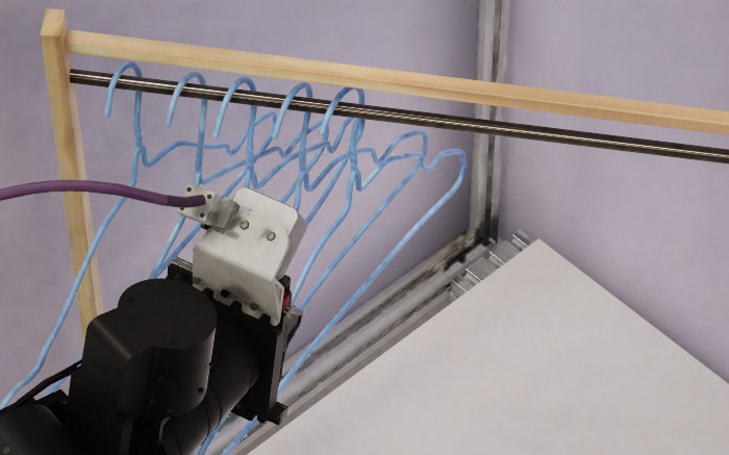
Measured from the camera, the blue hanger at (197, 169) is 5 feet away.
The wooden clothes rack at (100, 45) is at a depth of 5 feet.
The spot at (214, 60) is at a depth of 5 feet.
Looking through the camera, the spot at (288, 6) is about 6 feet away.
